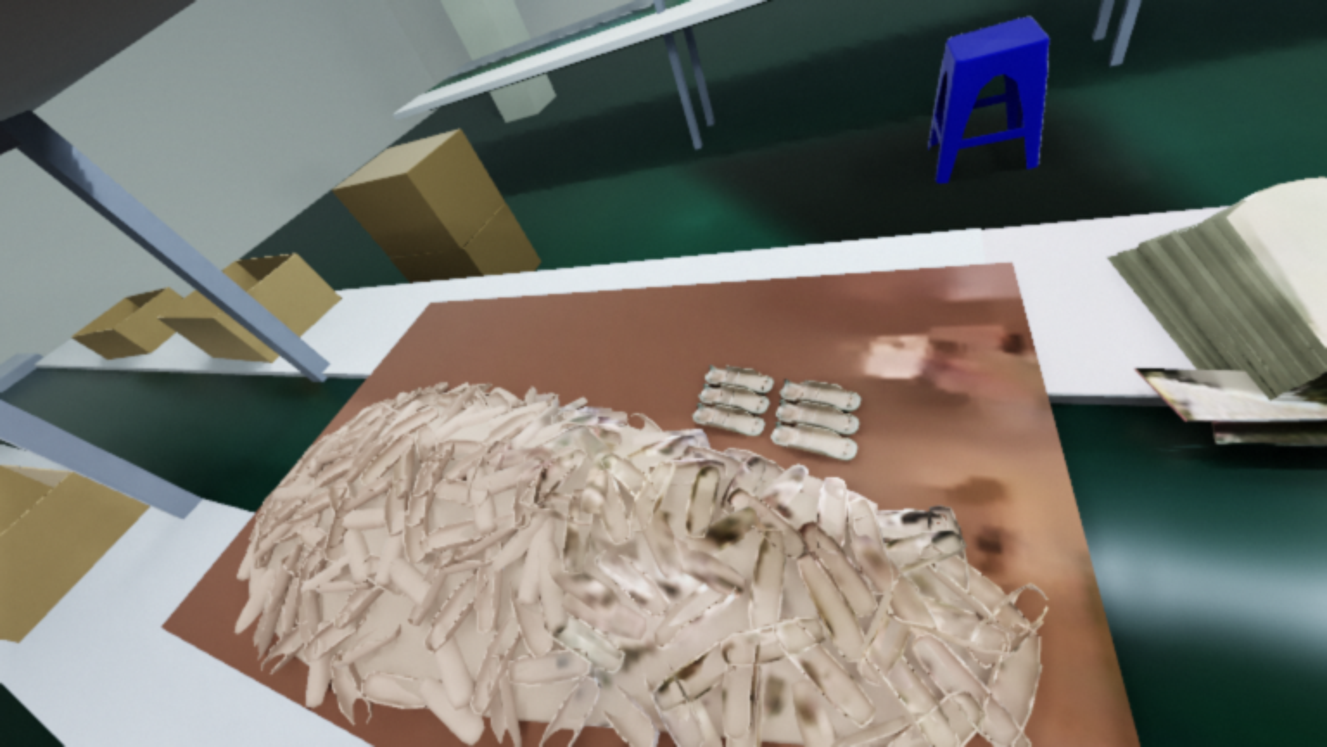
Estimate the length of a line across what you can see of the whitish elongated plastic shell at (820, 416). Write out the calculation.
Actual size ≈ 9.3 cm
Endpoints: (777, 408), (858, 424)
Size in pixels = sqrt((858 - 777)^2 + (424 - 408)^2) = 83 px
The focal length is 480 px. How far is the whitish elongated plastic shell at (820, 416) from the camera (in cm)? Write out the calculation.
Distance from the camera = focal length * actual size / size in pixels = 480 * 9.3 / 83 = 53.8 cm
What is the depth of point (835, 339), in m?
0.64
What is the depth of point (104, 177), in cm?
76.6
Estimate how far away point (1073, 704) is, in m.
0.34
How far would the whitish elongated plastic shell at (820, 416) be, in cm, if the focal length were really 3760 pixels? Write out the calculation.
Distance from the camera = focal length * actual size / size in pixels = 3760 * 9.3 / 83 = 421.3 cm
